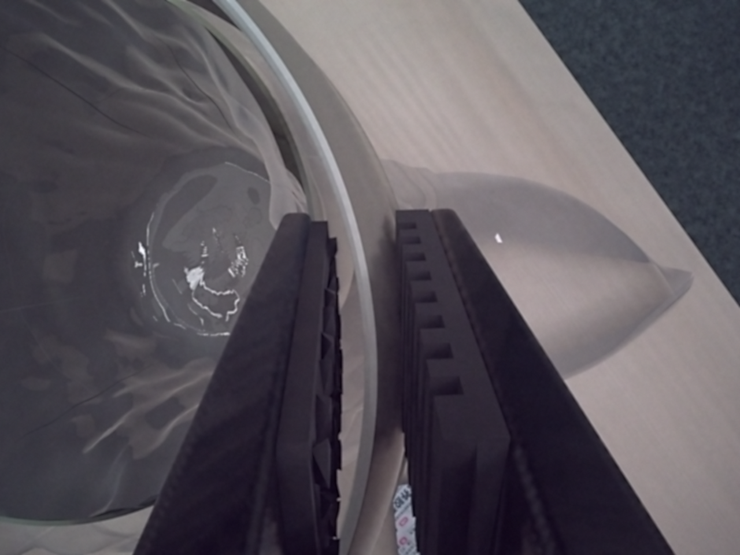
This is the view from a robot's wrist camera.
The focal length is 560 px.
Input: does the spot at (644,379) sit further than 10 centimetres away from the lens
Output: yes
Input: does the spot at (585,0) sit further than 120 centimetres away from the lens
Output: no
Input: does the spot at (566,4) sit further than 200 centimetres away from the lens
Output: no
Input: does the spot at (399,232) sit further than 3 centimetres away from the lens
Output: yes
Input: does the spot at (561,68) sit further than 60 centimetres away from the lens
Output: no
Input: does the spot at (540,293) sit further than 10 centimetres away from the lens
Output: yes
